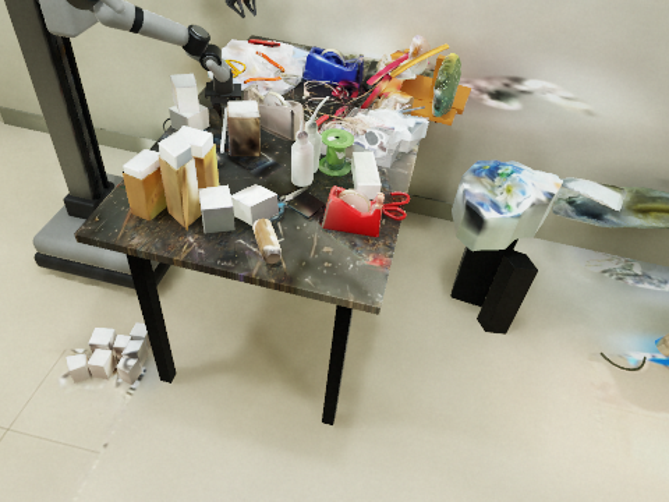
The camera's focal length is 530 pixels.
distance between the green spool at (328,165) and the brown block at (240,120) - 27 cm
distance between the blue tape dispenser at (336,63) and the small brown cylinder at (265,248) - 95 cm
distance between pixel (544,494) and the white block at (257,205) - 126 cm
